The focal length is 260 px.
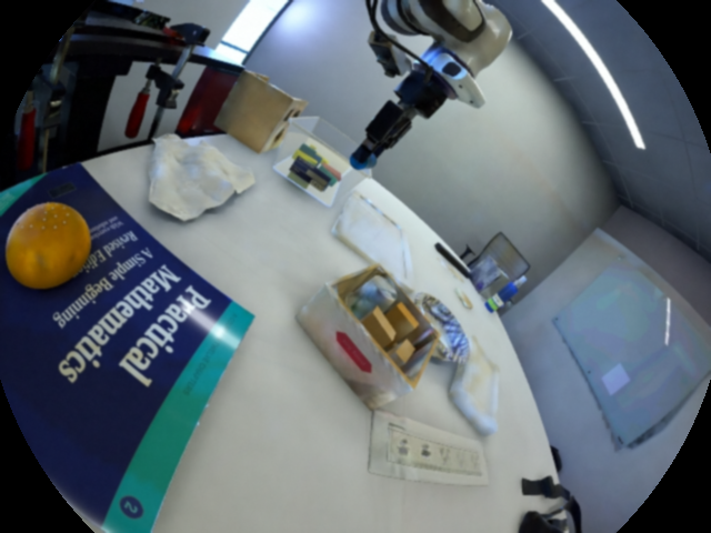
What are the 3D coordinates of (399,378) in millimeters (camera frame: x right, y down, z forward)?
(40, 103, 219)

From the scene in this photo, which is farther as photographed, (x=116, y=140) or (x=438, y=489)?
(x=116, y=140)

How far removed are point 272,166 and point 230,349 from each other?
0.456 meters

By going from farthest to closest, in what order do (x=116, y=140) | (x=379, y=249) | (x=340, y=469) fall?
(x=116, y=140) → (x=379, y=249) → (x=340, y=469)

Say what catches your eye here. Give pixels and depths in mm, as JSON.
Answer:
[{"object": "clear plastic container", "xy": [310, 149], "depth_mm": 455}, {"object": "white rectangular lid", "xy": [392, 244], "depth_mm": 624}]

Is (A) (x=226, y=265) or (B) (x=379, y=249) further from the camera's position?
(B) (x=379, y=249)

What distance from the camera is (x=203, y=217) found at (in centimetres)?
27.3

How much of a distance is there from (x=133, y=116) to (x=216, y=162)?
0.637 feet

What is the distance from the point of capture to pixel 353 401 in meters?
0.239

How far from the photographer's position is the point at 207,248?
24.8 centimetres

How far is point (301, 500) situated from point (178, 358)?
139 millimetres

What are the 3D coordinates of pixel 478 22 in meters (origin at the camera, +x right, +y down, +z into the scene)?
(0.165, -0.328, 0.205)

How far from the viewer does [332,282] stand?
24.9 centimetres

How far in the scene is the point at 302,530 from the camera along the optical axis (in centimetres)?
11.3

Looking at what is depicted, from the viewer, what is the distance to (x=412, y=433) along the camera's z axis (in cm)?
25.0

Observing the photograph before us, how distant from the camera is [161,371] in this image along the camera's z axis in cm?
10.5

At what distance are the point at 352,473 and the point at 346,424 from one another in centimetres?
5.0

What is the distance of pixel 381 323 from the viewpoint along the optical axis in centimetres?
25.9
